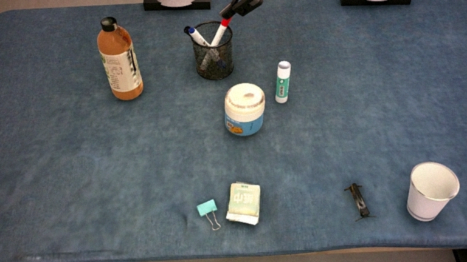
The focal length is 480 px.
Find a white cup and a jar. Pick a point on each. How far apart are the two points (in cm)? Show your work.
White cup: at (427, 205), depth ≈ 75.9 cm
Jar: at (244, 128), depth ≈ 91.8 cm
Gap in the image plane ≈ 31.3 cm
Depth gap = 91.8 - 75.9 = 15.9 cm
Total distance = √(gap in the image plane² + depth gap²) = √(31.3² + 15.9²) = 35.1 cm
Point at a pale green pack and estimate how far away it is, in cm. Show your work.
Location: (247, 205)
Opposite edges: (229, 200), (258, 205)
Apparent size = √((258 - 229)² + (205 - 200)²) = 29 px
True size ≈ 5.0 cm
Distance = focal length × true size / apparent size = 480 × 5.0 / 29 = 82.8 cm
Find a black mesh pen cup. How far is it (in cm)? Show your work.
Location: (219, 73)
Opposite edges: (195, 58), (232, 51)
Apparent size = √((232 - 195)² + (58 - 51)²) = 38 px
True size ≈ 8.1 cm
Distance = focal length × true size / apparent size = 480 × 8.1 / 38 = 102.3 cm
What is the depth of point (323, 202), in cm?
83.7
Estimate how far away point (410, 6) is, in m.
1.191
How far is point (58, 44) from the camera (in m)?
1.152
